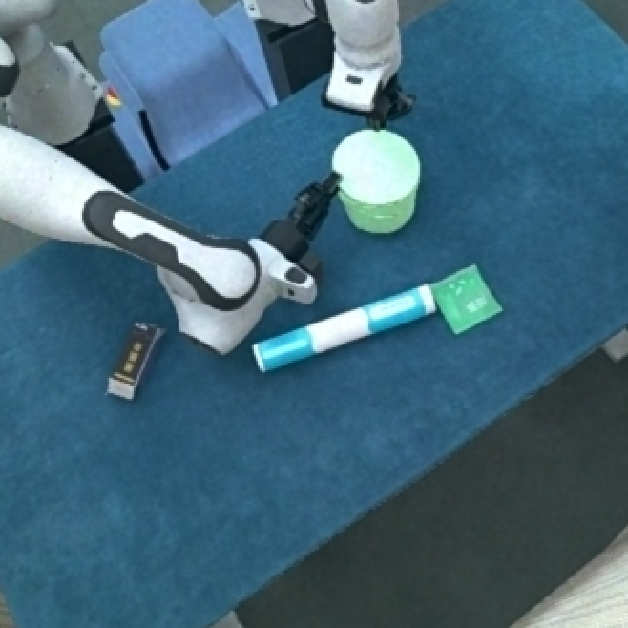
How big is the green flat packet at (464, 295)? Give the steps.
True span ≈ 9.0 cm
Opposite edges: (454, 275), (477, 322)
Span in the image = √((477 − 454)² + (322 − 275)²) = 52 px
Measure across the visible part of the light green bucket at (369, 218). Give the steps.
True span ≈ 11.3 cm
Opposite edges: (347, 213), (413, 202)
Span in the image = √((413 − 347)² + (213 − 202)²) = 67 px
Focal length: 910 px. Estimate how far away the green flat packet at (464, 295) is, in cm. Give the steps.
Depth = focal length × true span ÷ span in the image = 910 × 9.0 ÷ 52 = 157.5 cm
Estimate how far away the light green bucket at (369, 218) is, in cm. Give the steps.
Depth = focal length × true span ÷ span in the image = 910 × 11.3 ÷ 67 = 153.5 cm
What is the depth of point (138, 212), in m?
1.16
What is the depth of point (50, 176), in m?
1.13
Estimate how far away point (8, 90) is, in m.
1.14
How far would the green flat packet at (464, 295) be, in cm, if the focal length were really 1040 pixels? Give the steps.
Depth = focal length × true span ÷ span in the image = 1040 × 9.0 ÷ 52 = 180.0 cm
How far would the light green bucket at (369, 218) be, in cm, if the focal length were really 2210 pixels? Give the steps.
Depth = focal length × true span ÷ span in the image = 2210 × 11.3 ÷ 67 = 372.7 cm
